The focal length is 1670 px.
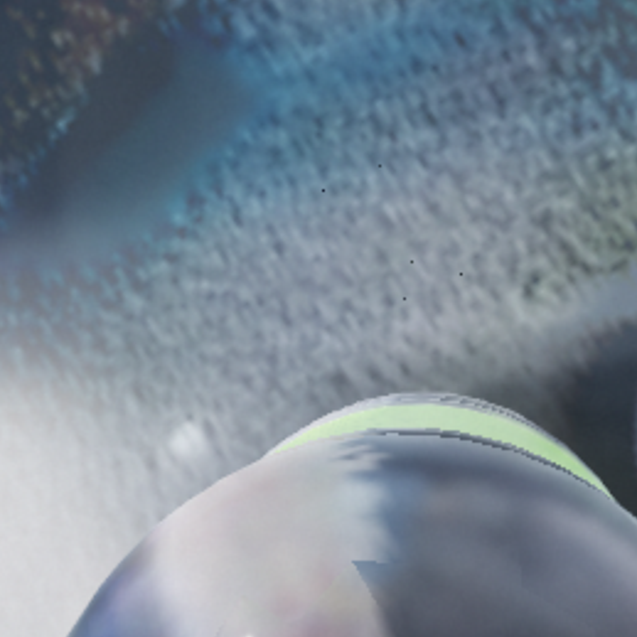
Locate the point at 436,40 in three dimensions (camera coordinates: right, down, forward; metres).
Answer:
(0.021, -0.049, 0.298)

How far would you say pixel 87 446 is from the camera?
0.301 metres

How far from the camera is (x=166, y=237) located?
0.302 meters

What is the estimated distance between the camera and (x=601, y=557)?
0.460 feet

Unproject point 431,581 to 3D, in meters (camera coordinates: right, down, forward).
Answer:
(0.009, 0.021, 0.133)

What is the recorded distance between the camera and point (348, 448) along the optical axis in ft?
0.501

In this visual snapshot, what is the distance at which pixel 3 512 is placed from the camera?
0.302 meters

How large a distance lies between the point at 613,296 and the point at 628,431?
2.4 centimetres

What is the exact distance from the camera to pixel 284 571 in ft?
0.445

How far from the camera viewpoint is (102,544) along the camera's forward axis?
0.983 ft

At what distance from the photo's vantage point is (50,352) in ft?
0.994

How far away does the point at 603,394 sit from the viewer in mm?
291

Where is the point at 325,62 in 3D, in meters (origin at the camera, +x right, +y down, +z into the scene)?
(0.001, -0.045, 0.300)
